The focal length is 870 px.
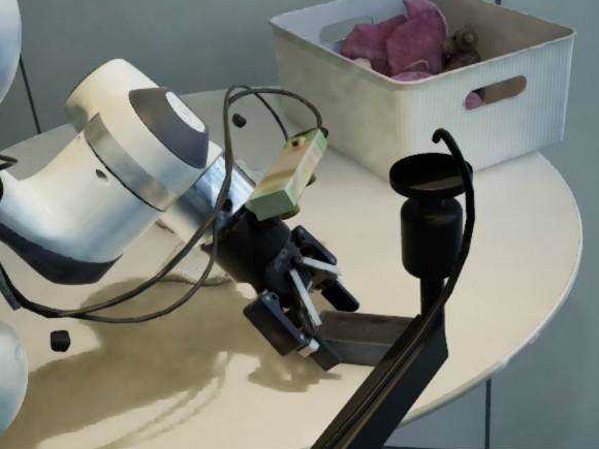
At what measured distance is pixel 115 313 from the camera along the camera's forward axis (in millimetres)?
969

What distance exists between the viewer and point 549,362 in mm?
2031

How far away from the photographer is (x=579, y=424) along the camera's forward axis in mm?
2111

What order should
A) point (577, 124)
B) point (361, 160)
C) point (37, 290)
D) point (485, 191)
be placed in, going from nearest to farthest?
point (37, 290) → point (485, 191) → point (361, 160) → point (577, 124)

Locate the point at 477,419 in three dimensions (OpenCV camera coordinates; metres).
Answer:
(0.440, 0.482, 2.154)

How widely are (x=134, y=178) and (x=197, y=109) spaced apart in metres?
0.81

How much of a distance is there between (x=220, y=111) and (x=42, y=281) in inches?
20.42

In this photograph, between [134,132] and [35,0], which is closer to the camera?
[134,132]

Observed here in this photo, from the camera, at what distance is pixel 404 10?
1.46 meters

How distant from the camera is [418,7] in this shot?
1.35 meters

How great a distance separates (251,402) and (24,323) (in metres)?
0.30

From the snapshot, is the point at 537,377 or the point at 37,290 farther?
the point at 537,377

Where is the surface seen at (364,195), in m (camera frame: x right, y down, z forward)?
(0.086, -0.038, 1.156)

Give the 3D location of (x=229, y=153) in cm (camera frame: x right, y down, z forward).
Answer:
(-6.3, -6.5, 78.8)

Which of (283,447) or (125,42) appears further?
(125,42)

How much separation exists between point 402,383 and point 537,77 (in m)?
0.78

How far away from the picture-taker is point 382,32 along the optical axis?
137.9cm

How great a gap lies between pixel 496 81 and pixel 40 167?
0.69 metres

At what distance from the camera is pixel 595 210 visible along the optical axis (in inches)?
71.33

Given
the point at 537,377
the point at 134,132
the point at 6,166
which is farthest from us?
the point at 537,377

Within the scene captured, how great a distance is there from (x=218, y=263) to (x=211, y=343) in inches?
4.68

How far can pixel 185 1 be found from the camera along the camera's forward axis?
171.8 cm

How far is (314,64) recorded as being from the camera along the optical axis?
1248mm
